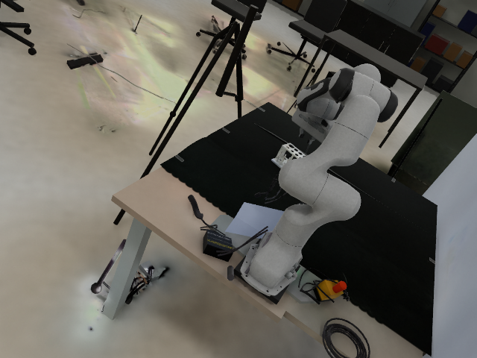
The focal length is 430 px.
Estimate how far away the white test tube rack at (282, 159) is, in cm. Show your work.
Real size ≈ 12.5 cm
Edges: (279, 166), (295, 147)
Size in pixels = √((295 − 279)² + (166 − 147)²) = 25 px
Distance = focal length × real size / size in pixels = 430 × 12.5 / 25 = 215.0 cm
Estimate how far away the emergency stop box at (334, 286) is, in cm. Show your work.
Real size ≈ 6.7 cm
Edges: (327, 280), (342, 294)
Size in pixels = √((342 − 327)² + (294 − 280)²) = 21 px
Distance = focal length × real size / size in pixels = 430 × 6.7 / 21 = 137.2 cm
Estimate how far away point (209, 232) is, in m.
1.428
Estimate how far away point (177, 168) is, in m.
1.716
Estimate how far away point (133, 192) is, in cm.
151.2
